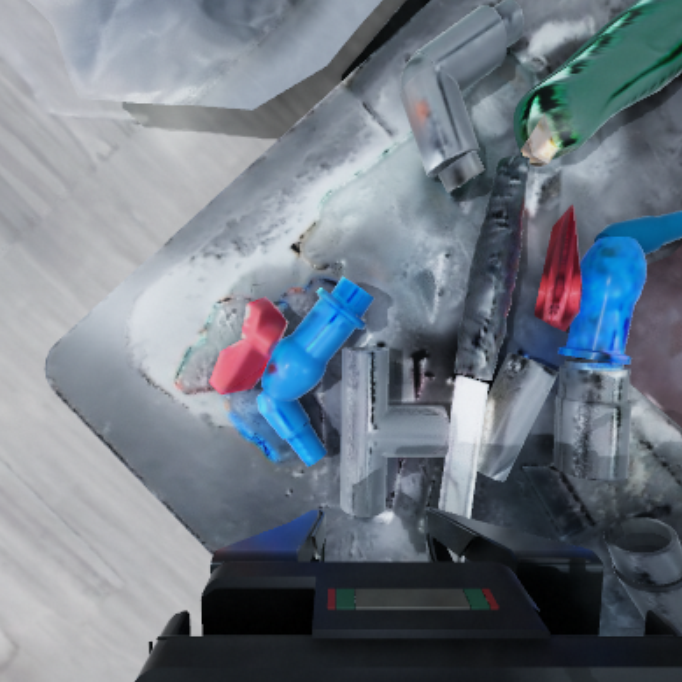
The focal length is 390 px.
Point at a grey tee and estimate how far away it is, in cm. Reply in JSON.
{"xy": [393, 428], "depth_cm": 19.2}
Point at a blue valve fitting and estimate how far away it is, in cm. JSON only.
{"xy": [616, 279], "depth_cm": 18.1}
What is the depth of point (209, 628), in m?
0.086
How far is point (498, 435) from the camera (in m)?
0.195
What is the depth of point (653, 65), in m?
0.179
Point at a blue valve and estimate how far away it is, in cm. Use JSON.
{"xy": [332, 316], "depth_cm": 18.6}
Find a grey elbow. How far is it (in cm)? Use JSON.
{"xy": [453, 151], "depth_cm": 18.0}
